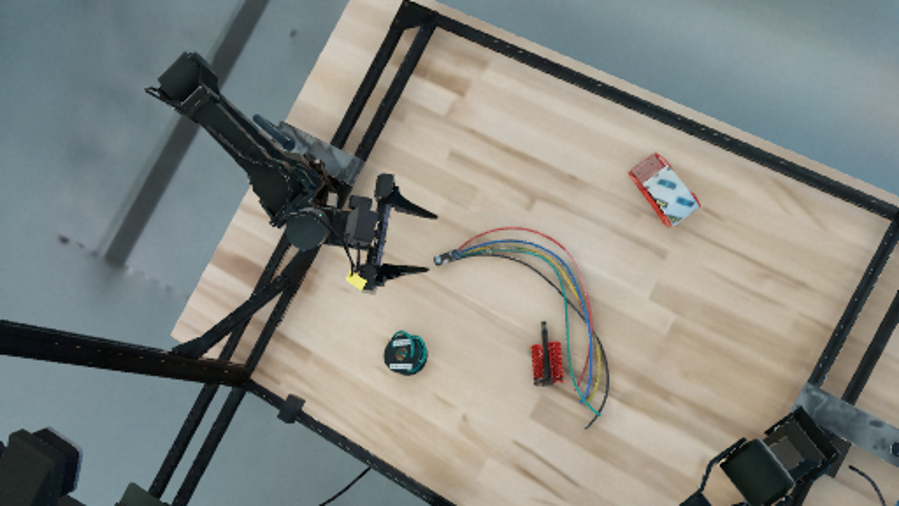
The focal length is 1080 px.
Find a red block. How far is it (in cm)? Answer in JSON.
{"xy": [557, 355], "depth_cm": 177.7}
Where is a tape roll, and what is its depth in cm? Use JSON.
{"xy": [659, 181], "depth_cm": 170.9}
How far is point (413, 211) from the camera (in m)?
1.655
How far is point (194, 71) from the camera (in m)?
1.679
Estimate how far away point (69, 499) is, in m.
1.817
